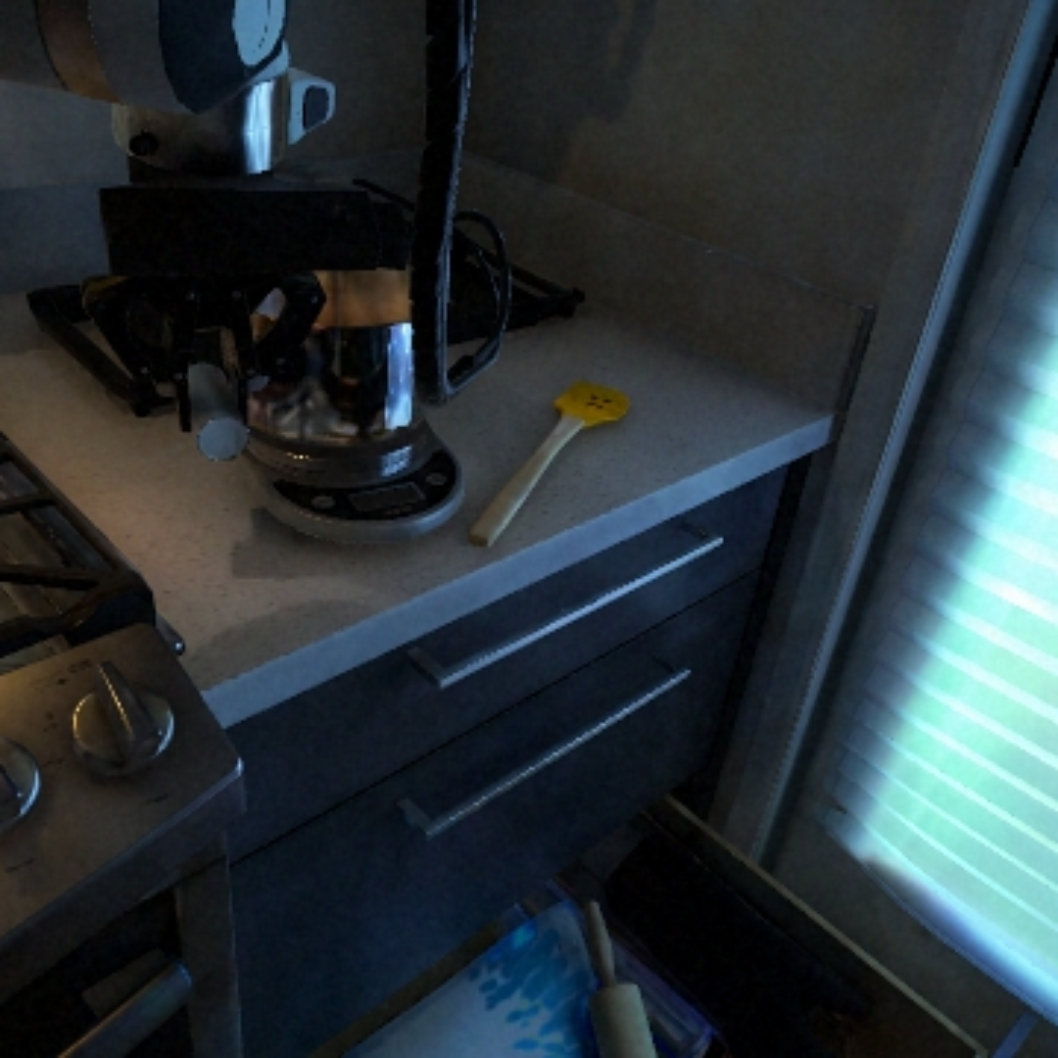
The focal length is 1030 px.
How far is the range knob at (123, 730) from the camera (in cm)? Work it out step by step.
True span ≈ 5.2 cm
Endpoints: (76, 702), (164, 754)
Apparent span = √((164 - 76)² + (754 - 702)²) = 102 px
Depth = focal length · true span / apparent span = 1030 · 5.2 / 102 = 52.5 cm
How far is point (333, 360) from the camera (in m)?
0.710
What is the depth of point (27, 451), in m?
0.789
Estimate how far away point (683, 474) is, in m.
0.890
